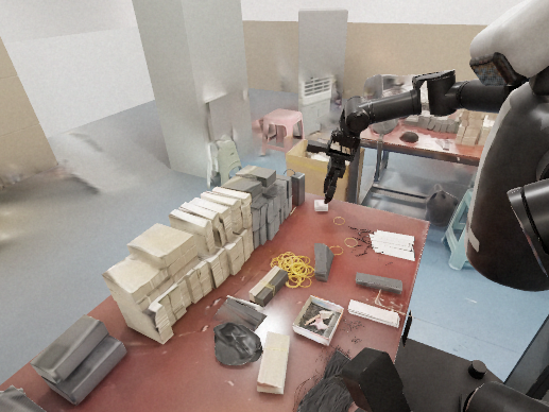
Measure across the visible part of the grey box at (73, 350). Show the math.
Actual span: about 7.6 cm
Opposite edges: (59, 336), (82, 360)
Span in pixels = sqrt((82 - 59)^2 + (360 - 336)^2) = 33 px
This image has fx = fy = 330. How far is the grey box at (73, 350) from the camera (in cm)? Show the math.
Distance = focal length * actual span / span in pixels = 330 * 7.6 / 33 = 76.0 cm
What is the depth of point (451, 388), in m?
1.192
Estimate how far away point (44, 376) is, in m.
0.706
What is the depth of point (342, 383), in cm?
50.9
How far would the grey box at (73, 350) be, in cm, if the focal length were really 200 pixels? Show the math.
Distance = focal length * actual span / span in pixels = 200 * 7.6 / 33 = 46.1 cm
